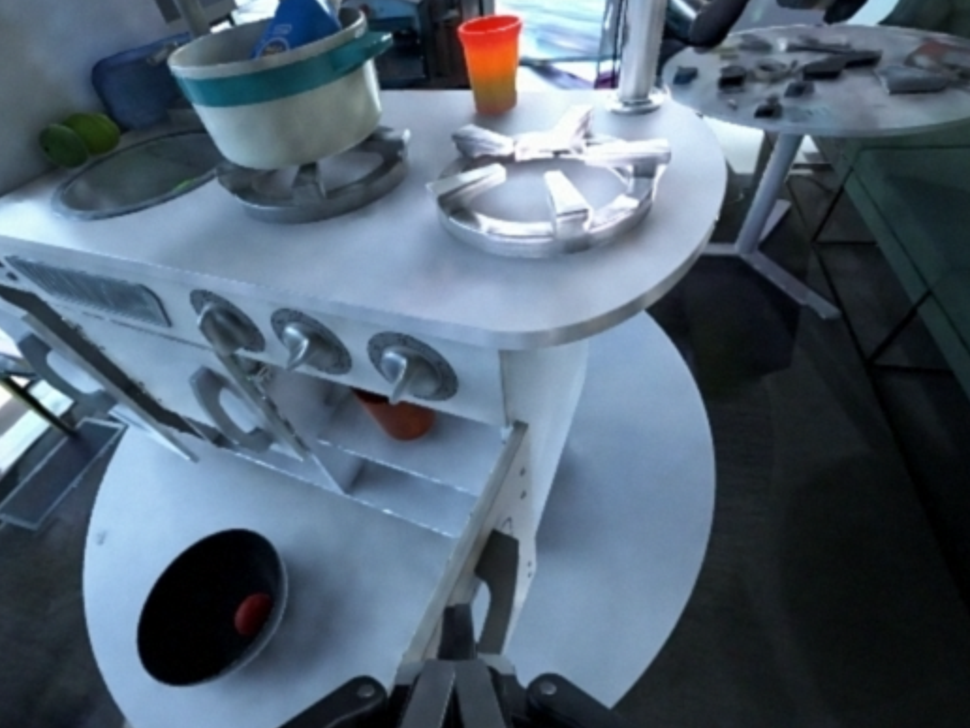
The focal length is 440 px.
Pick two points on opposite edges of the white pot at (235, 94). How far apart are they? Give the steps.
Actual span ≈ 11.4 cm
Edge pixels: (197, 112), (375, 68)
Span in the image = √((375 - 197)² + (112 - 68)²) = 183 px
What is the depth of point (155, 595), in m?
0.538
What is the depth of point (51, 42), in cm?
40.3
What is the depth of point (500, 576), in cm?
23.8
